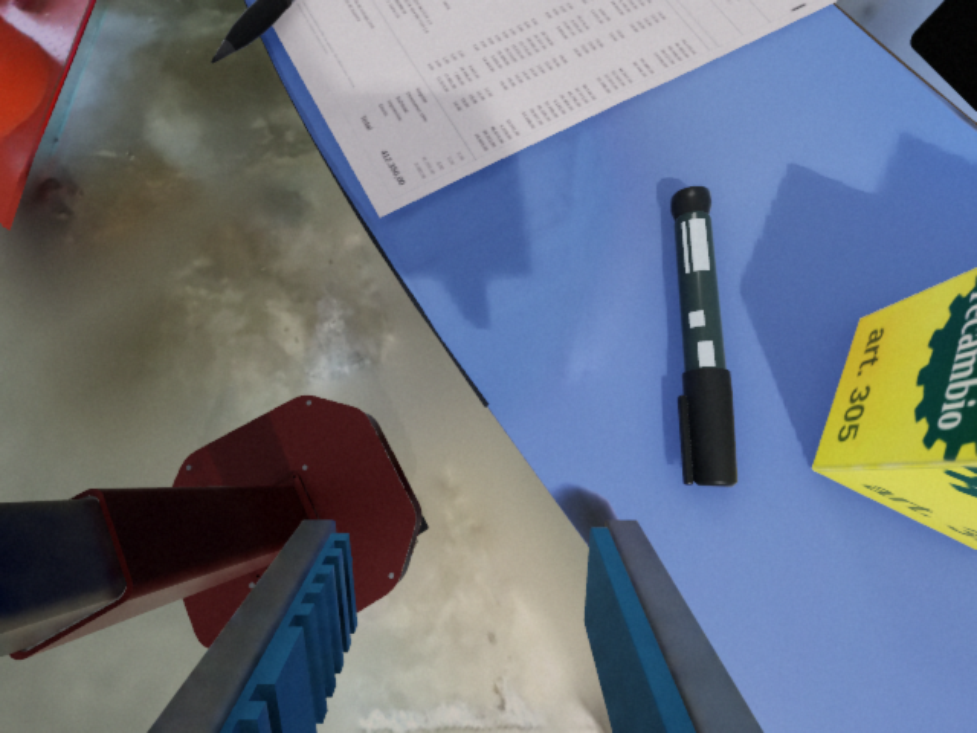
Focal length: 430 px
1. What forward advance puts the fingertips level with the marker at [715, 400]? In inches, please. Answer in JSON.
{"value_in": 3.6}
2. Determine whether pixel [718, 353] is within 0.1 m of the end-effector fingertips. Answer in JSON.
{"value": false}
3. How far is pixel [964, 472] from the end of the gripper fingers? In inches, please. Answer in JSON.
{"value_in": 5.8}
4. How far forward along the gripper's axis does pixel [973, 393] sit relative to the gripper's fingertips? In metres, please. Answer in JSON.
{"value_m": 0.054}
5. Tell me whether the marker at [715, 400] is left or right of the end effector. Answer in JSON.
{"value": "right"}
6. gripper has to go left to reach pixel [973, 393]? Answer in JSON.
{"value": false}
